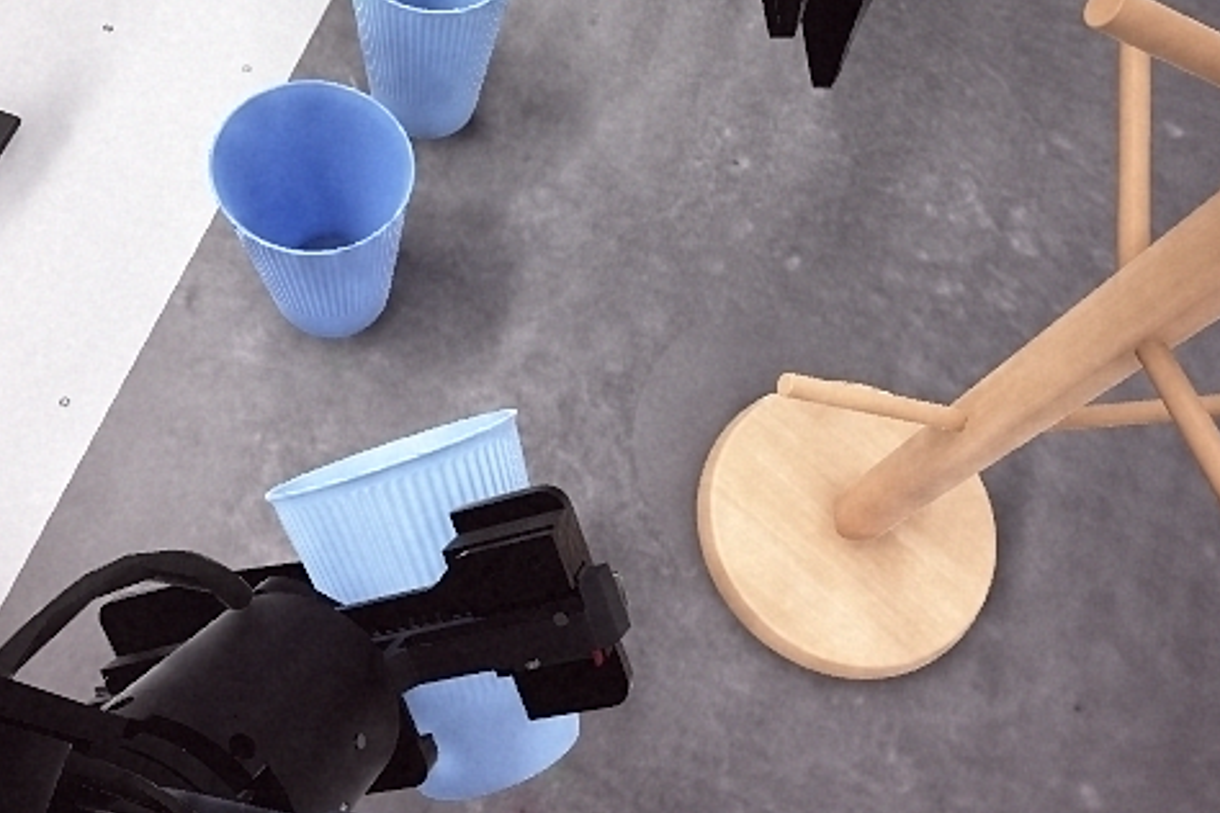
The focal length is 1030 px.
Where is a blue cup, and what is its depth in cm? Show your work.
Pixel: (312, 194)
Edge pixels: (265, 88), (387, 298)
Apparent span = sqrt((387 - 265)^2 + (298 - 88)^2) = 243 px
True span ≈ 11.2 cm
Distance = focal length * true span / apparent span = 1030 * 11.2 / 243 = 47.5 cm
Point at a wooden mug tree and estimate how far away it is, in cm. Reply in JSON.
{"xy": [850, 500], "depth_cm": 49.8}
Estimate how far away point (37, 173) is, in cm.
54.4
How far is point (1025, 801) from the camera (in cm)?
49.8
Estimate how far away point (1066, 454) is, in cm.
56.8
